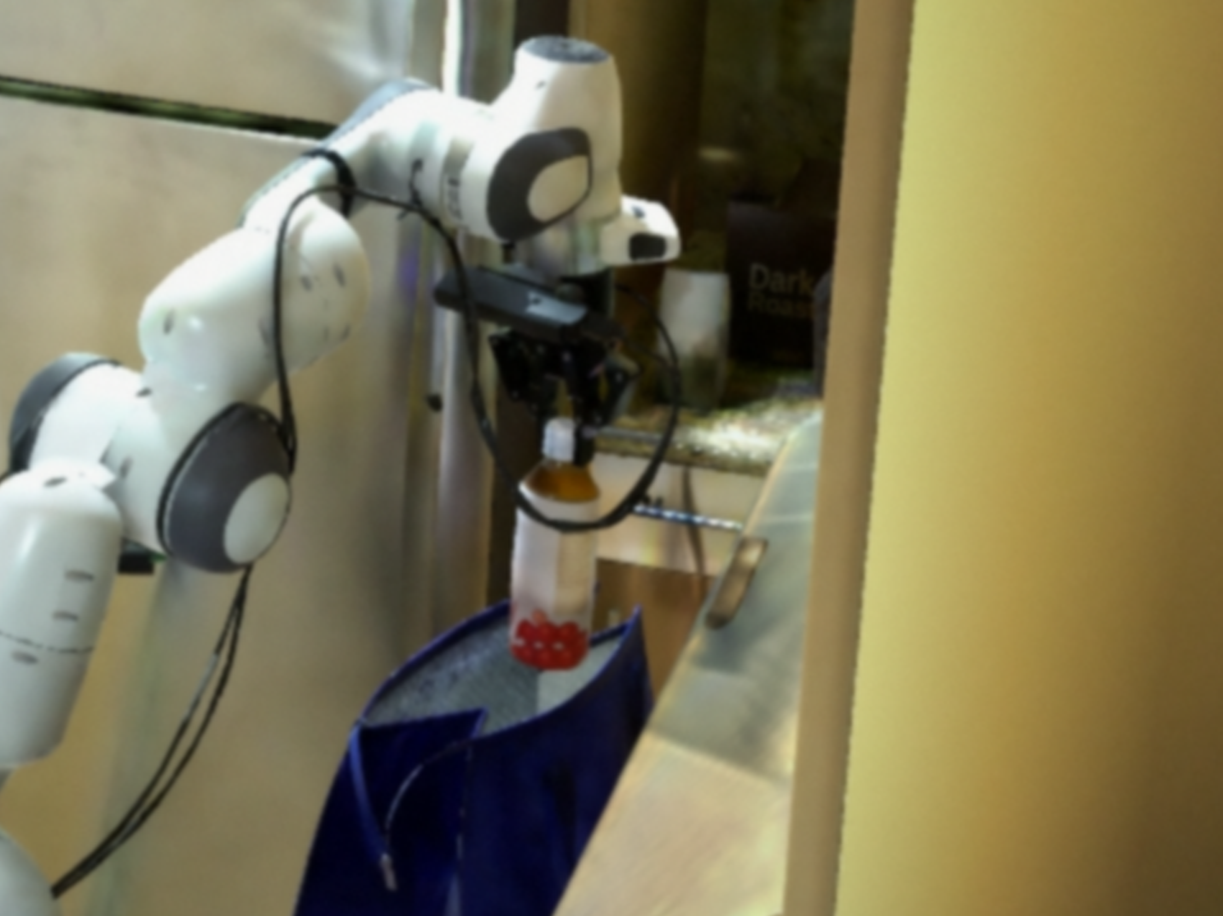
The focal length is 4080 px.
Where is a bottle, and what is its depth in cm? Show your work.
Location: (548, 633)
Edges: (512, 587), (593, 595)
Size in the image = sqrt((593 - 512)^2 + (595 - 587)^2) = 81 px
Real size: about 6.6 cm
Depth = focal length * real size / size in the image = 4080 * 6.6 / 81 = 332.4 cm
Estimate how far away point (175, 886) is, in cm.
449.4
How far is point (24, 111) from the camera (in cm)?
418.6
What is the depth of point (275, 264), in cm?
286.6
